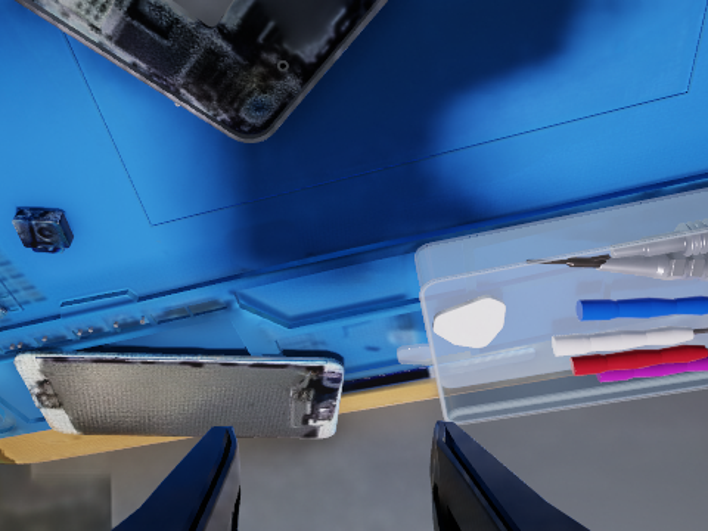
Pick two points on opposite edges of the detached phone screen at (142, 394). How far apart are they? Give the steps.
True size ≈ 14.9 cm
Edges: (29, 392), (340, 399)
Apparent size = sqrt((340 - 29)^2 + (399 - 392)^2) = 311 px
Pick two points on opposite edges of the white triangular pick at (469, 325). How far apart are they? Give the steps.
True size ≈ 2.8 cm
Edges: (441, 336), (505, 312)
Apparent size = sqrt((505 - 441)^2 + (336 - 312)^2) = 68 px
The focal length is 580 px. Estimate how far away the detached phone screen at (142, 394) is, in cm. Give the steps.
Distance = focal length * true size / apparent size = 580 * 14.9 / 311 = 27.8 cm
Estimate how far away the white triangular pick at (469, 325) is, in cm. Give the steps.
Distance = focal length * true size / apparent size = 580 * 2.8 / 68 = 23.9 cm
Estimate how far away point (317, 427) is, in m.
0.31
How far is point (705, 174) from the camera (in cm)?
20.2
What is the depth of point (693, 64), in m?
0.17
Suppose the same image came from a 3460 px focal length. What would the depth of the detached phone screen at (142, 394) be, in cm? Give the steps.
Distance = focal length * true size / apparent size = 3460 * 14.9 / 311 = 165.8 cm
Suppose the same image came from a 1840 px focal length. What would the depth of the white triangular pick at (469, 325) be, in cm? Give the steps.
Distance = focal length * true size / apparent size = 1840 * 2.8 / 68 = 75.8 cm
